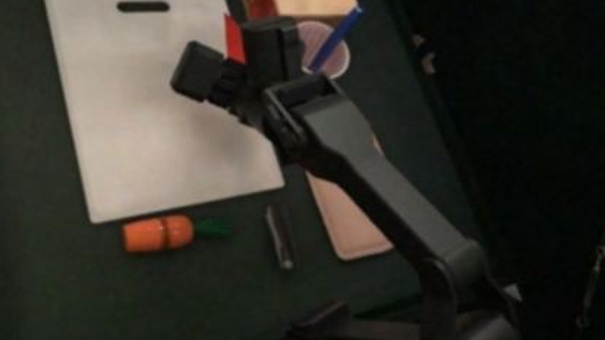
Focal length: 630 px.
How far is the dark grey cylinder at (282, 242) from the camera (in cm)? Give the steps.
Physical size ≈ 9.5 cm
Opposite edges: (273, 205), (289, 269)
Apparent size = √((289 − 273)² + (269 − 205)²) = 66 px
Distance = focal length × physical size / apparent size = 630 × 9.5 / 66 = 90.7 cm
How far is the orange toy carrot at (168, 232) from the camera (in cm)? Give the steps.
Physical size ≈ 13.8 cm
Opposite edges: (123, 239), (226, 224)
Apparent size = √((226 − 123)² + (239 − 224)²) = 104 px
Distance = focal length × physical size / apparent size = 630 × 13.8 / 104 = 83.6 cm
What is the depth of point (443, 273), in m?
0.512
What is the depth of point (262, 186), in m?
0.945
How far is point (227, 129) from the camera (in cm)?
96.1
